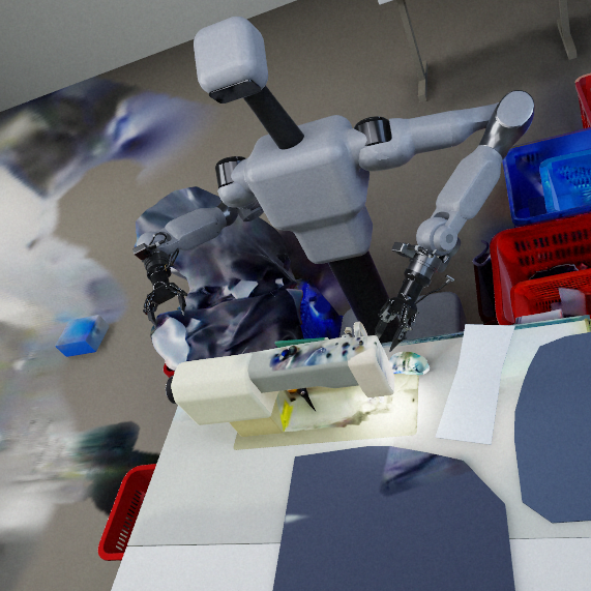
- Please tell me the depth of the mottled rag seen at <412, 360> as seen from the camera.
A: 2.09 m
B: 0.99 m
C: 1.44 m
D: 3.04 m
- C
- Okay, and how long is the sewing machine seen at <233, 394>?
A: 0.42 m
B: 0.60 m
- B
- What's the 3D distance the sewing machine seen at <233, 394> to the mottled rag seen at <412, 360>?
A: 0.75 m
B: 1.26 m
C: 0.44 m
- C
